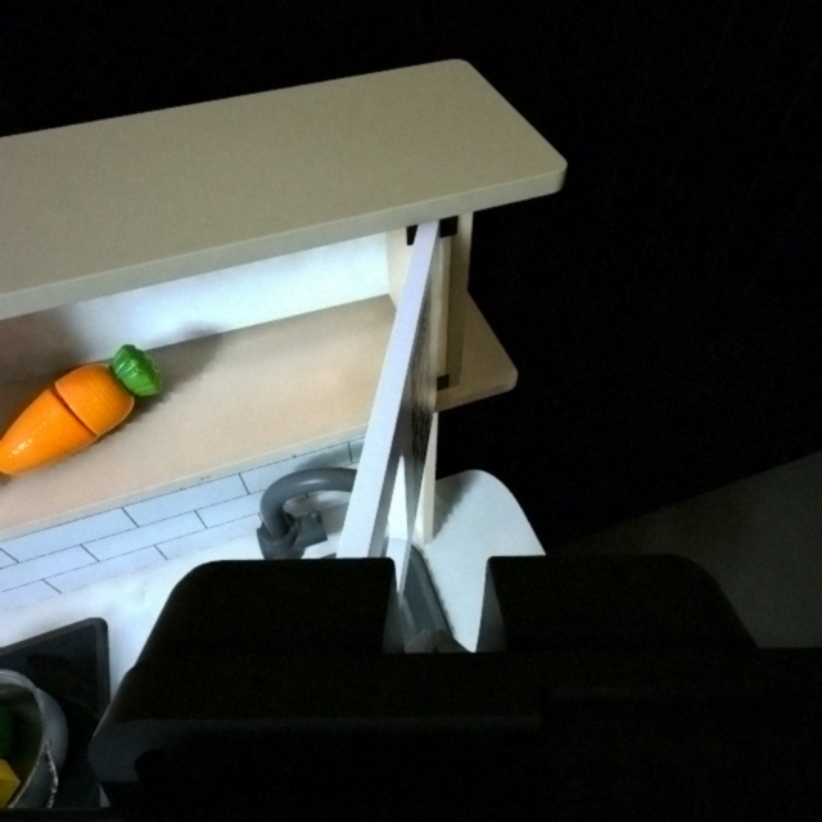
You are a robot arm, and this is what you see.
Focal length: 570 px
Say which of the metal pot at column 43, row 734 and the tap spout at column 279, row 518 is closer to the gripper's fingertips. the tap spout
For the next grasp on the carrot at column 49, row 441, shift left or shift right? left
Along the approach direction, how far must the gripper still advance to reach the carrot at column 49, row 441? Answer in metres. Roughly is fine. 0.15 meters
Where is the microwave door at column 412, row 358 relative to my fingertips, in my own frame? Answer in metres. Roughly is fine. left by 0.01 meters / up by 0.05 meters / forward by 0.08 meters
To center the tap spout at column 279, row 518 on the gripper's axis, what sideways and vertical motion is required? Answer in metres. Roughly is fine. left by 0.12 meters / down by 0.19 meters
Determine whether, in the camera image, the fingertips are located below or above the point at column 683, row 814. above
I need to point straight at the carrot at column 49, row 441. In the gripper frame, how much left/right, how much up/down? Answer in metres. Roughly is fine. left by 0.20 meters / down by 0.03 meters
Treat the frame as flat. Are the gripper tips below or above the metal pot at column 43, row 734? above
